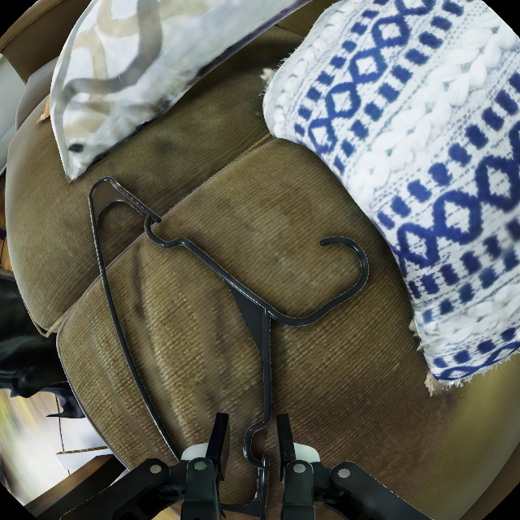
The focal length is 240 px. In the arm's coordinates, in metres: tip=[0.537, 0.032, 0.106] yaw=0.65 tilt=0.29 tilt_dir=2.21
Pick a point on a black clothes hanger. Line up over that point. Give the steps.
Black clothes hanger: pixel (258, 318)
Spot straight below the gripper: (254, 395)
Error right in the image ~ 0.003 m
Error up in the image ~ 0.064 m
Image right, in the arm's axes = (cos(yaw), sin(yaw)) = (cos(0.65), sin(0.65)) = (0.796, 0.605)
Image up, in the arm's axes = (-sin(yaw), cos(yaw)) = (-0.605, 0.796)
Move = error right * image right + error up * image up = 0.003 * (0.796, 0.605) + 0.064 * (-0.605, 0.796) = (-0.036, 0.053) m
Goal = tip + move = (0.537, 0.032) + (-0.036, 0.053) = (0.501, 0.085) m
Distance to move = sqrt((-0.036)**2 + 0.053**2) = 0.064 m
Already lined up (within 0.02 m)? 0.064 >= 0.02, so no
